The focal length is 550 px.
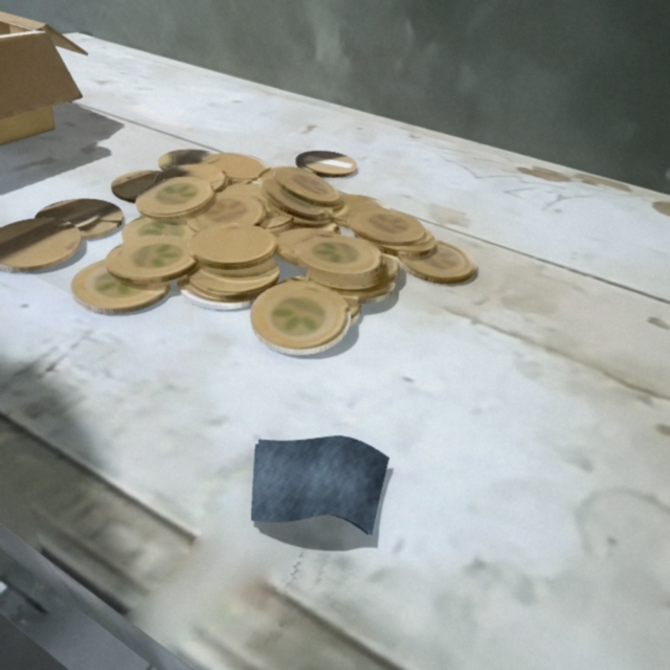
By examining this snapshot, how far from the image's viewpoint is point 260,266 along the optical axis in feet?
1.099

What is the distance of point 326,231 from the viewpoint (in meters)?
0.373

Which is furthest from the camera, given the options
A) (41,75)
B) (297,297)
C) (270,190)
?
(41,75)

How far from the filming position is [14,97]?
0.402m

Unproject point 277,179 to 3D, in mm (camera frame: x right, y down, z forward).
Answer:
(-42, -114, 402)

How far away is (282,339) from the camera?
0.286m

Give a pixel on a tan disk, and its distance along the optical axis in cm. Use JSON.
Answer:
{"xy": [137, 252], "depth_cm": 33.1}

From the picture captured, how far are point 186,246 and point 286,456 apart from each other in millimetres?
172

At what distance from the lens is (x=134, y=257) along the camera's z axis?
1.074 ft

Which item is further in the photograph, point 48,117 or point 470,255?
point 48,117

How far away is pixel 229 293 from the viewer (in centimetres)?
31.0

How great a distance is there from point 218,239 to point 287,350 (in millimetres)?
103

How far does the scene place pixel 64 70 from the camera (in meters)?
0.438

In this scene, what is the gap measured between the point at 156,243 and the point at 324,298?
11.6 cm

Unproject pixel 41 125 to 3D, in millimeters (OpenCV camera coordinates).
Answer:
(-254, -181, 474)

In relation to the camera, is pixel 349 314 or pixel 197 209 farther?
pixel 197 209

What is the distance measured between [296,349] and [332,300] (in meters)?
0.041

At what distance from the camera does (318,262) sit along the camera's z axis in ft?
1.071
